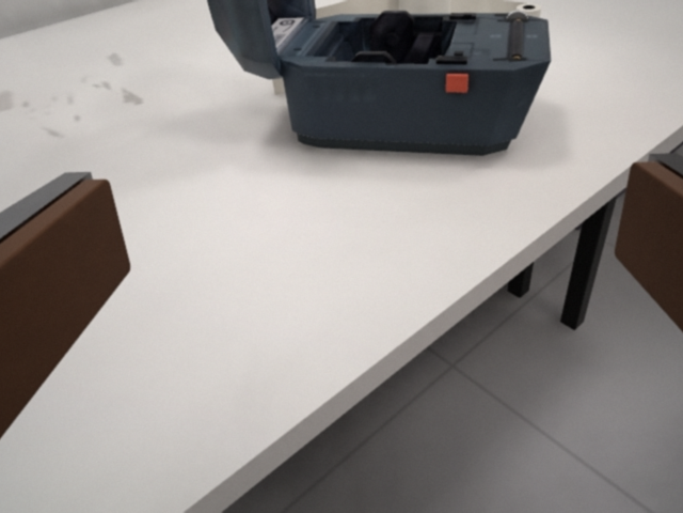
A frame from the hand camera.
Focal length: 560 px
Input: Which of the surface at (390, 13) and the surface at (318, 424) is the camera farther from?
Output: surface at (390, 13)
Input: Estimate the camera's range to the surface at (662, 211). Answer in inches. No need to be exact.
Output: 3
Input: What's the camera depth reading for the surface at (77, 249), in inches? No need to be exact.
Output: 3
